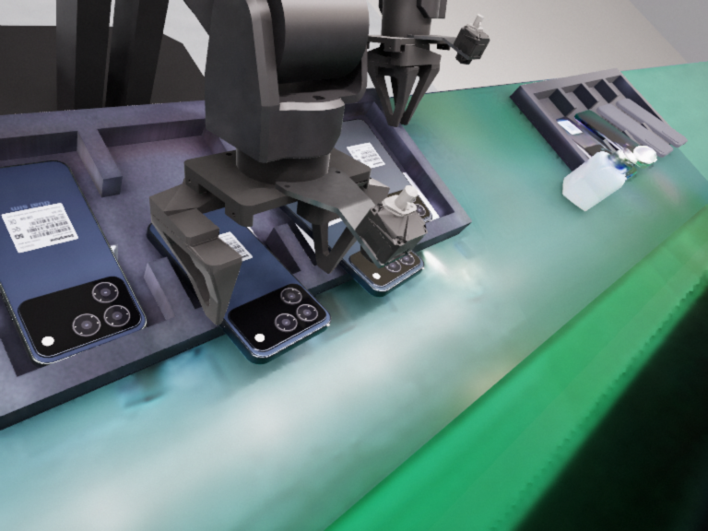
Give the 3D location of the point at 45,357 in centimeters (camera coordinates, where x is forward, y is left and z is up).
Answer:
(31.8, 20.3, -6.0)

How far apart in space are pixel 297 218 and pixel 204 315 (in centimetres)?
14.2

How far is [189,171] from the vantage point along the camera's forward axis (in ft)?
0.924

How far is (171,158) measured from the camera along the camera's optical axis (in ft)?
1.497

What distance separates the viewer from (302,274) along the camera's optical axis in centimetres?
42.7

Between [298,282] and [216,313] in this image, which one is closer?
[216,313]

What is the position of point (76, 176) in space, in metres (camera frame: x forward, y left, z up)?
(0.402, 0.230, 0.074)

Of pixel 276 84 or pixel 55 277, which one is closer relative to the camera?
pixel 276 84

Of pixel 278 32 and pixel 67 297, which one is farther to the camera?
pixel 67 297

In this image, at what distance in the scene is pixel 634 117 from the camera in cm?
107.2

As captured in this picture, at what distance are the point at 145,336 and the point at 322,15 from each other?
238mm

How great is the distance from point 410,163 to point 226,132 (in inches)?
14.56

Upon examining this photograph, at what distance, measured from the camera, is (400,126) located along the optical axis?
2.014 feet

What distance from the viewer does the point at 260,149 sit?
0.249 metres

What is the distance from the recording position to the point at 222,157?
29.8 centimetres

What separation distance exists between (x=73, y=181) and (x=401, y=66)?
1.159 feet

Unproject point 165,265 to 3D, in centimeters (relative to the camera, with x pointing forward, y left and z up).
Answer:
(37.2, 14.5, 0.0)

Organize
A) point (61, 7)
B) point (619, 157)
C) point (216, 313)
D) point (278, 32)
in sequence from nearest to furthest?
point (278, 32)
point (216, 313)
point (619, 157)
point (61, 7)

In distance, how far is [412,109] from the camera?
598mm

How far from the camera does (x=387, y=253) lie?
0.803 feet

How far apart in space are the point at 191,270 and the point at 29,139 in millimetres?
195

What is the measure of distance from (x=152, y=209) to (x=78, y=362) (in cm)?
11.5

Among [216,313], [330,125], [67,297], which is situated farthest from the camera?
[67,297]
